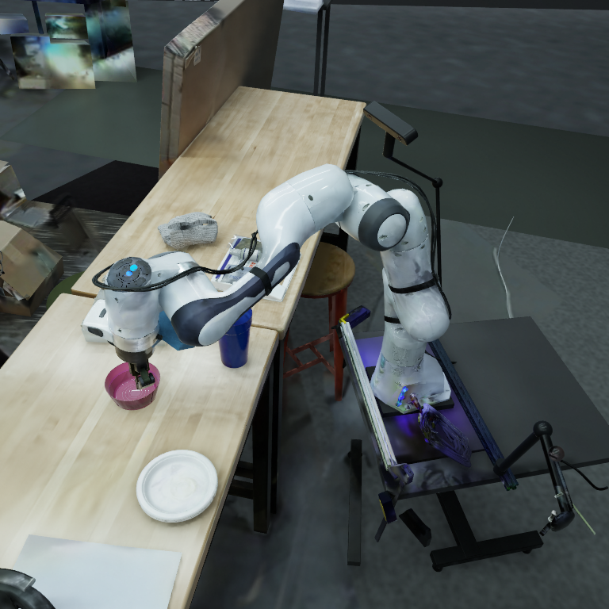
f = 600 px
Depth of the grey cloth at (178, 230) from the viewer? 1.72 meters
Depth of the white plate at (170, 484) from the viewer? 1.17 meters
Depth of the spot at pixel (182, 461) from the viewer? 1.21 meters
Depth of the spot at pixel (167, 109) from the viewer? 2.10 meters
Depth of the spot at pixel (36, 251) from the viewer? 2.94 meters
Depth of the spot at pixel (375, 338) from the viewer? 1.83 meters
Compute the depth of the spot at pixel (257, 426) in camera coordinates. 1.70 meters
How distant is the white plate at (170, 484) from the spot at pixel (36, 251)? 2.15 meters
